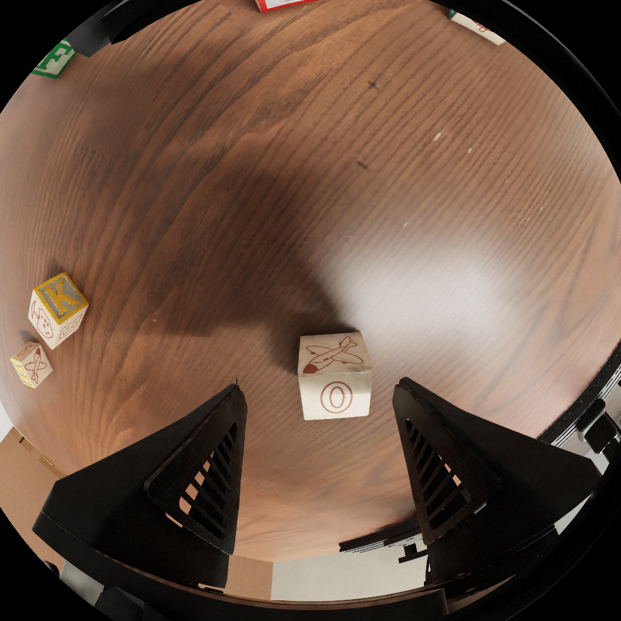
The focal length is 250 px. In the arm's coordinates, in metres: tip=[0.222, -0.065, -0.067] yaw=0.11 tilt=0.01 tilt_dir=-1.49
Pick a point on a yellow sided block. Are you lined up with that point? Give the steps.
Yellow sided block: at (29, 361)
Where the gripper would land: (319, 387)
Gap right in the picture ≈ -0.246 m
Gap up in the picture ≈ -0.005 m, ignoring height (the point only appears above the landing spot because of the viewpoint)
Picture right, in the arm's axes = (cos(yaw), sin(yaw)) = (cos(0.11), sin(0.11)) = (0.994, 0.110)
Picture up, in the arm's axes = (-sin(yaw), cos(yaw)) = (-0.110, 0.994)
Move = gap right × picture right + gap up × picture up = -0.246 × (0.994, 0.110) + (-0.005) × (-0.110, 0.994) = (-0.244, -0.032) m
New position = tip + move = (0.222, -0.065) + (-0.244, -0.032) = (-0.022, -0.097) m
Distance to move = √((-0.244)² + (-0.032)²) = 0.246 m
Lined up (within 0.02 m)? 0.246 ≥ 0.02, so no
